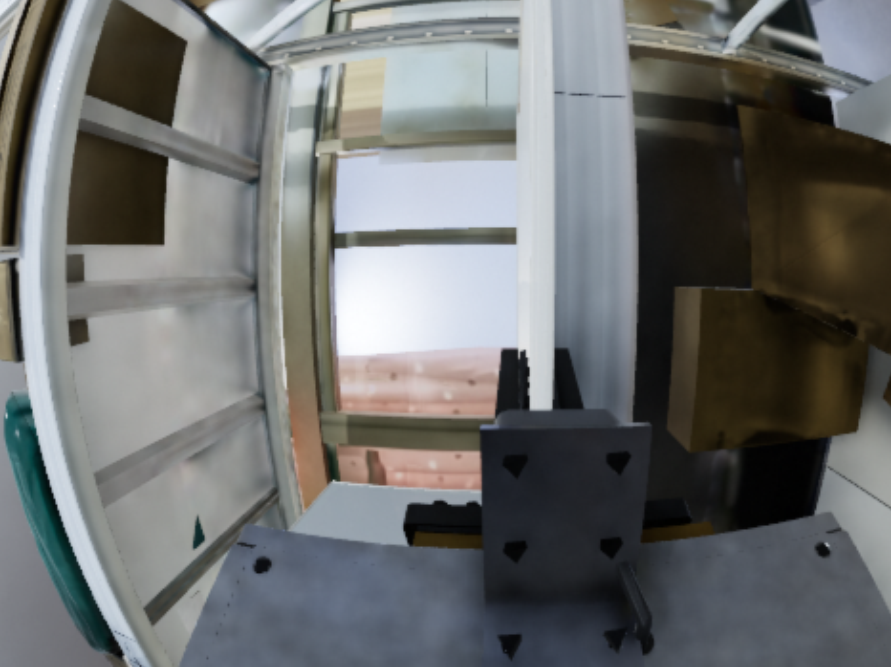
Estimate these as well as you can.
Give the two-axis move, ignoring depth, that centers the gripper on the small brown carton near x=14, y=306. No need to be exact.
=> left: 42 cm, then up: 2 cm
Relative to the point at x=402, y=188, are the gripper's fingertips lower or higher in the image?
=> lower
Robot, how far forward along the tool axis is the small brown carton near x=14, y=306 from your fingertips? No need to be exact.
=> ~3 cm
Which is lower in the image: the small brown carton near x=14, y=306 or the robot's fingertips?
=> the robot's fingertips
